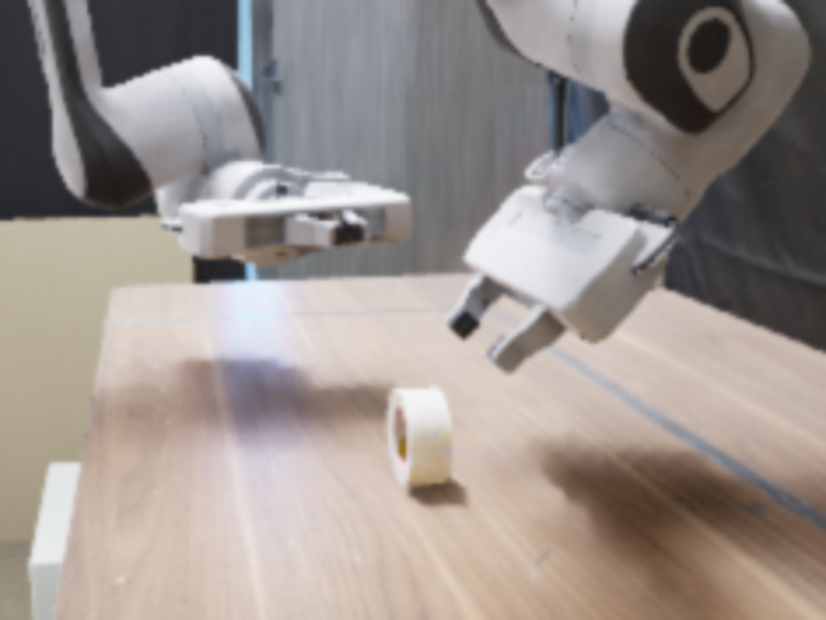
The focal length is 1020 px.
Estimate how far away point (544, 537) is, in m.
0.627
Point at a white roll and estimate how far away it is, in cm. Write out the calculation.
Position in the image: (411, 408)
Edge pixels: (420, 389), (420, 482)
Span in pixels = 482 - 389 = 93 px
True span ≈ 6.2 cm
Distance from the camera = focal length × true span / span in pixels = 1020 × 6.2 / 93 = 68.0 cm
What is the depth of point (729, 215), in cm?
120.4
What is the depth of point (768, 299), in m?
1.146
